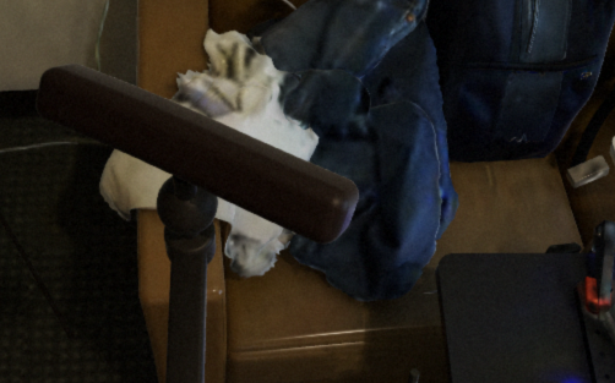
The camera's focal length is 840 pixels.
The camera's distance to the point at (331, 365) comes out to 1.3 m.
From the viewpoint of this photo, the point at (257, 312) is 1.3 m away.
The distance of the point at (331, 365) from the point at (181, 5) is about 0.6 m.
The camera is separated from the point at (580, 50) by 1.3 m.
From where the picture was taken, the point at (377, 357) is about 1.3 m away.
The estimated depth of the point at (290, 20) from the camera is 1.2 m.
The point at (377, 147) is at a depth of 1.2 m.
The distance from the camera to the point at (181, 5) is 1.2 m.
